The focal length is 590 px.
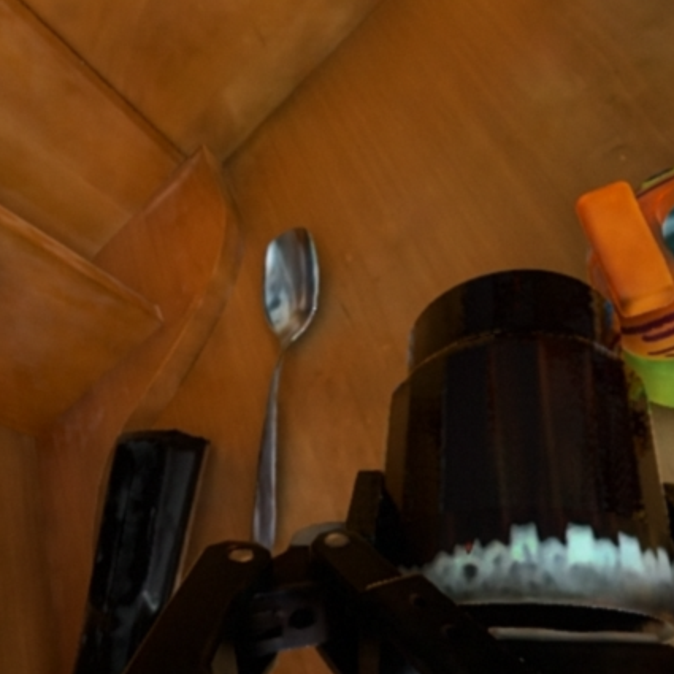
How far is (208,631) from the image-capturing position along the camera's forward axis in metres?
0.085

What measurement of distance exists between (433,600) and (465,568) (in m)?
0.022

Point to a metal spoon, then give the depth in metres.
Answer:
(289,275), 0.383 metres

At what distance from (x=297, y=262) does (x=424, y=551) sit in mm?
281

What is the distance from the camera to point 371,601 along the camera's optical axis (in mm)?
88

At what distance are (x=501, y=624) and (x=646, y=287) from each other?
0.369 feet

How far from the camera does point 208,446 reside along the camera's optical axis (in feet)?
1.184

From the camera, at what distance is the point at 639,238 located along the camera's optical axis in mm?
196

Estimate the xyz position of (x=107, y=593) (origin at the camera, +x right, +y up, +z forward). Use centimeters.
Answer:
(-12.5, -14.3, 31.0)

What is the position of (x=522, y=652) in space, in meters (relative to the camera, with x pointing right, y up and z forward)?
(0.030, -0.050, 0.081)

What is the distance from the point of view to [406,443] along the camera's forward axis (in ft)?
0.449

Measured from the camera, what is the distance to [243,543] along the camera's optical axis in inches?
4.41

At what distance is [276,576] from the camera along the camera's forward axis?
0.358ft

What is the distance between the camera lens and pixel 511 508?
0.359 ft

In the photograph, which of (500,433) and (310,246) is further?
(310,246)

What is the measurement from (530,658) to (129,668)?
61 mm
